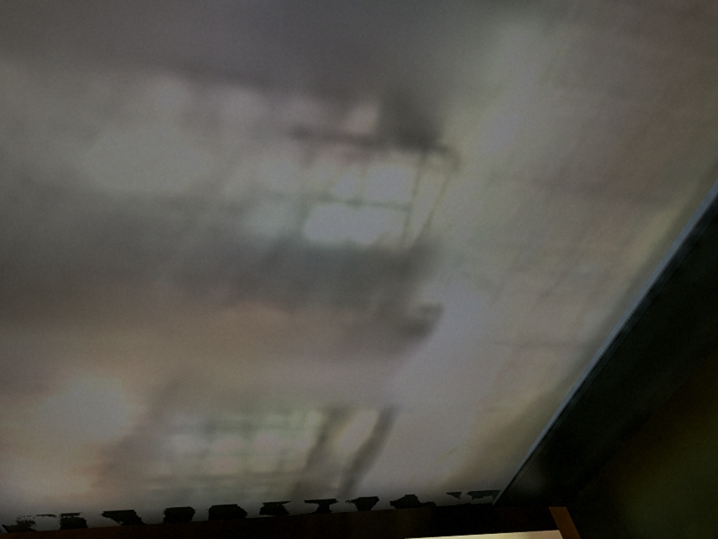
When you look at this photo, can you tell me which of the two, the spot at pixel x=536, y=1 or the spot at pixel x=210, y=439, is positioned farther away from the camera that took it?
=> The spot at pixel x=210, y=439
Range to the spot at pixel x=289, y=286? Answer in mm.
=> 304 mm
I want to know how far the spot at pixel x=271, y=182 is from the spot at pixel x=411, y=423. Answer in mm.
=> 318 mm
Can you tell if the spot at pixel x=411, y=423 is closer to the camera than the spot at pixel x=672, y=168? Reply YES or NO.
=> NO
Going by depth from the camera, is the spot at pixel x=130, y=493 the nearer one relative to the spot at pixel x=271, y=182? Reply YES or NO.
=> NO
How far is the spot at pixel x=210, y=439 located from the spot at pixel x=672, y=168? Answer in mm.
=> 492 mm
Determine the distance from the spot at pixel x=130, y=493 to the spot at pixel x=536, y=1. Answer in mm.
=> 609 mm
